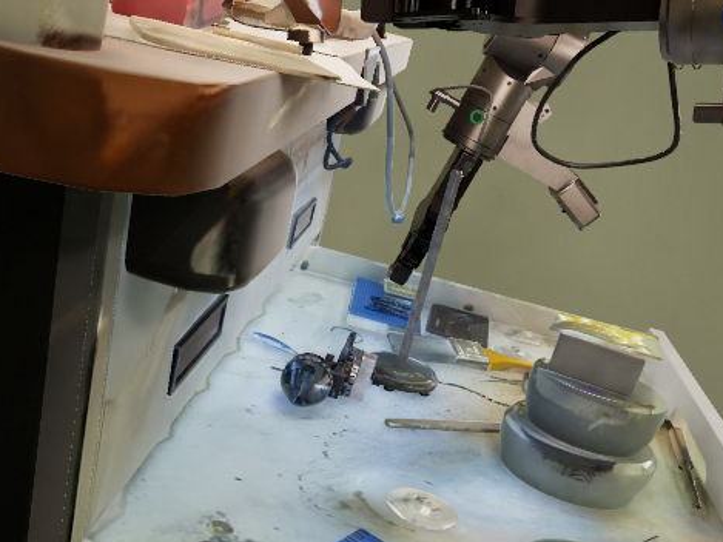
Query: Does a 13 cm opening suffice to grasp the grey stepped cylinder at (622, 413) across its width? Yes or no?
Result: Yes
Query: Measure the straight-line distance from the clear round disc at (432, 518) to the round stand at (406, 368). Reply in plain English.
Result: Around 24.2 cm.
Query: Which is at less depth: the round stand at (406, 368) or the grey stepped cylinder at (622, 413)? Reply in plain English.
Result: The grey stepped cylinder, it seems.
